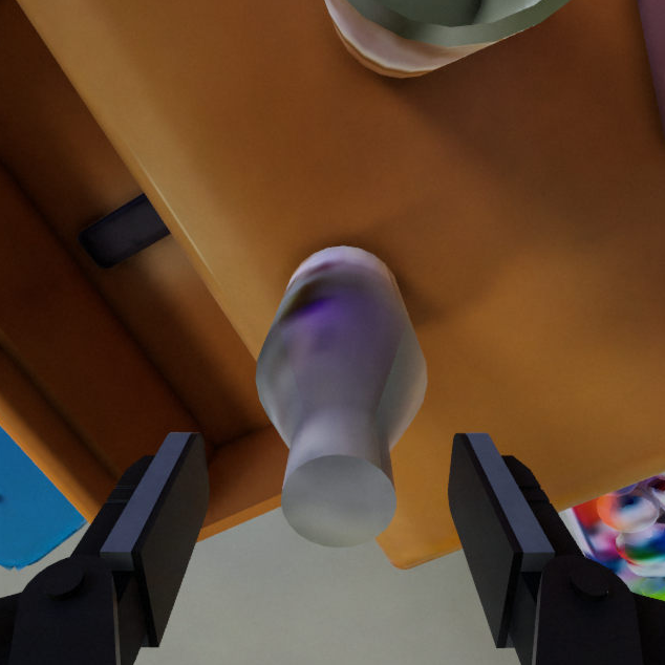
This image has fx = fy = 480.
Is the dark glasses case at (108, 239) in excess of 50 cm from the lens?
No.
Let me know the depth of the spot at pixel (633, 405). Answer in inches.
About 10.3 in from the camera.
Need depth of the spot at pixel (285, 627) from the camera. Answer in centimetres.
About 102.0 cm.
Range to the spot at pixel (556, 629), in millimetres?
63 mm or so.
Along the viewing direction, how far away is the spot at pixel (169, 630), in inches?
Approximately 40.6 in.
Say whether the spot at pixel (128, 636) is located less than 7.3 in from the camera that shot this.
Yes.
